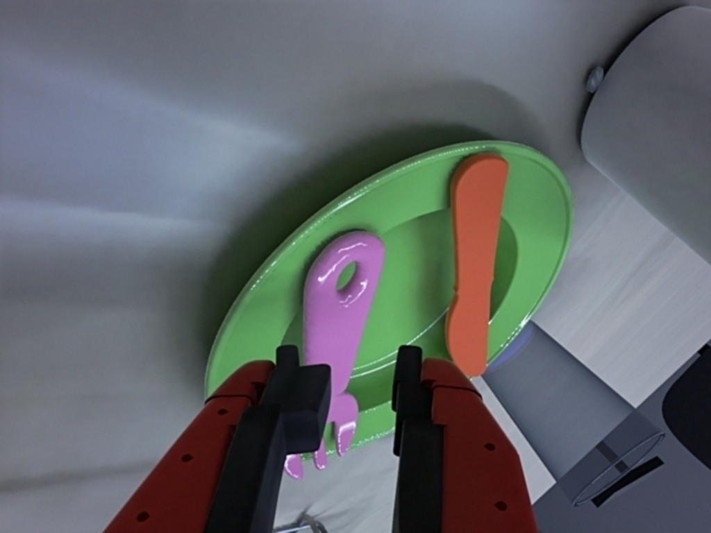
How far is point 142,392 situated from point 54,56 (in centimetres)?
9.2

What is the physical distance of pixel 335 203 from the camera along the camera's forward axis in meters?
0.109

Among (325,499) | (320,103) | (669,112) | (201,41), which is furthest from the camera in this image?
(325,499)

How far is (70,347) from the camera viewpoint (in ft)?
0.398

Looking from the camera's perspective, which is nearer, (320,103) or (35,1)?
(35,1)

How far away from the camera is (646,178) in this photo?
14.4cm

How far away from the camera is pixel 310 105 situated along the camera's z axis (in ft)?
0.366

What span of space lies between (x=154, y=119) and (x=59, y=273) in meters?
0.039

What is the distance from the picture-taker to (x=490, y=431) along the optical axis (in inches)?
3.27

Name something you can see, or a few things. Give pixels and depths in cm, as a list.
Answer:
- orange knife (475,199): 12.7 cm
- transparent cup (582,458): 19.1 cm
- pink fork (335,334): 13.2 cm

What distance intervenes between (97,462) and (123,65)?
0.391 ft

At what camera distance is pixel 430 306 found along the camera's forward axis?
0.186 meters

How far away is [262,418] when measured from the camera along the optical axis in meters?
0.084

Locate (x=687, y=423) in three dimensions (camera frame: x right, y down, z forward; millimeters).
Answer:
(914, 434, 1423)

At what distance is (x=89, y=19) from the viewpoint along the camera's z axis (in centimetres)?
8.2

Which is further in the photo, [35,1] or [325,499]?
[325,499]

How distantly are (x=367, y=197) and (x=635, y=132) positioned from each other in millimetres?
83

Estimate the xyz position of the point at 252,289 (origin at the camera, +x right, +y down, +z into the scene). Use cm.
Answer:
(-2.3, 0.5, 11.3)
